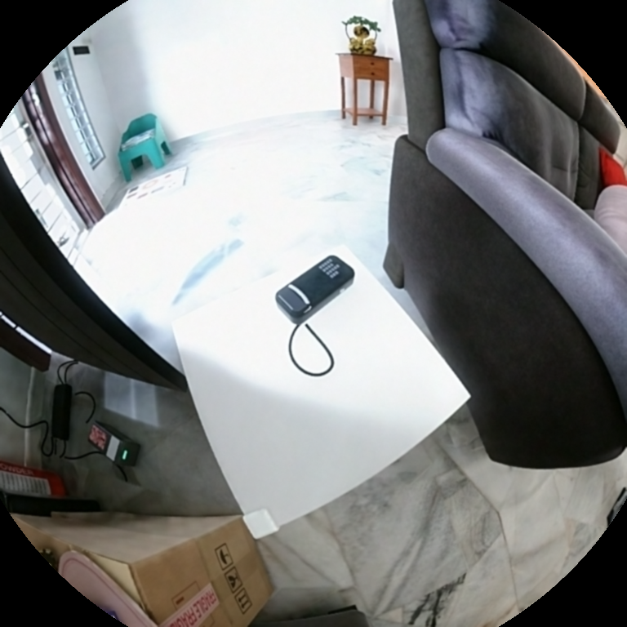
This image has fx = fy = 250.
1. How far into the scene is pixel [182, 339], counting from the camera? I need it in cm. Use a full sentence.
From where the picture was taken, pixel [182, 339] is about 35.7 cm away.
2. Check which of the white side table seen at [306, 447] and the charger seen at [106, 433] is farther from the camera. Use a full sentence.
Seen from the camera, of the white side table seen at [306, 447] and the charger seen at [106, 433] the further one is the charger.
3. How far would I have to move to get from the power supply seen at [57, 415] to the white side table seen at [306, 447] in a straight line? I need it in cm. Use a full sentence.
The 3D distance between the power supply seen at [57, 415] and the white side table seen at [306, 447] comes to 100.7 cm.
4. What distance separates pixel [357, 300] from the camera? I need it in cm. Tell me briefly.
In camera coordinates, pixel [357, 300] has a depth of 38.8 cm.
